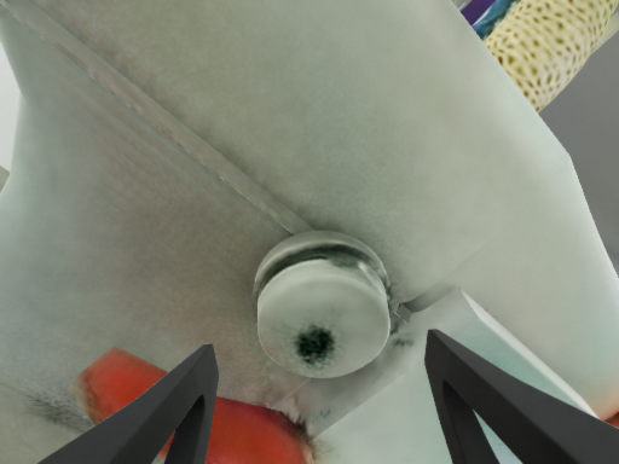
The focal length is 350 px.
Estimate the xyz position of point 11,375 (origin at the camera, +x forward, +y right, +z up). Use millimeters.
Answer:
(162, -138, -66)

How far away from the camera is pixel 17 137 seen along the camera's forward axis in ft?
0.398

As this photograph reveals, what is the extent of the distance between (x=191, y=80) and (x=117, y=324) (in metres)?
0.107

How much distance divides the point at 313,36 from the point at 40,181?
0.105 meters

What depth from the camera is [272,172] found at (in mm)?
120

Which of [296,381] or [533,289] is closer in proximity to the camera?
[533,289]

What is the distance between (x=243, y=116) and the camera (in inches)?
4.36

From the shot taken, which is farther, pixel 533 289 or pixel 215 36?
pixel 533 289

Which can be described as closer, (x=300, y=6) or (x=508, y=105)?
(x=300, y=6)

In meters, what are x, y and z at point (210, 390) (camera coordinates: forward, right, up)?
(0.106, -0.030, -0.048)

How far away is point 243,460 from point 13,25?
158mm

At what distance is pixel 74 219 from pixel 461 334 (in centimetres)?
14.8

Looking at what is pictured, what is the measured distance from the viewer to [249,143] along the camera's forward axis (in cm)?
11.5

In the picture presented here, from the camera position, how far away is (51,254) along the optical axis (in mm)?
134

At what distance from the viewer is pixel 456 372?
3.42 inches

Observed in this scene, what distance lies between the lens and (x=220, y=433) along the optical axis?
0.129m

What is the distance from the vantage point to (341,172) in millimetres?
120
